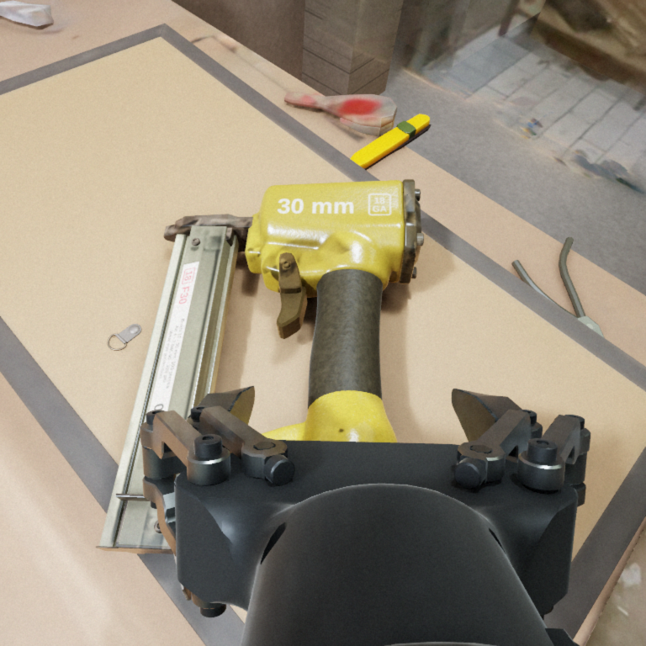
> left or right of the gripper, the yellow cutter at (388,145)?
right
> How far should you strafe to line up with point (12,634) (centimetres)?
left 20.1 centimetres
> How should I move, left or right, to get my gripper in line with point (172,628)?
left
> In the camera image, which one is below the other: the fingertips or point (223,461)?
point (223,461)
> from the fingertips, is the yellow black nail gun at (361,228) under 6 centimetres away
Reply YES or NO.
NO
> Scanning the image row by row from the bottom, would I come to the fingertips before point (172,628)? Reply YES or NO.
NO
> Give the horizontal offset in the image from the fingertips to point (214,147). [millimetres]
left 107 millimetres
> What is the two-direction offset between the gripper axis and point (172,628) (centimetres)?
left 10.7 centimetres; down 16.7 centimetres
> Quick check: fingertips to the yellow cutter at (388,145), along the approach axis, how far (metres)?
0.357 metres
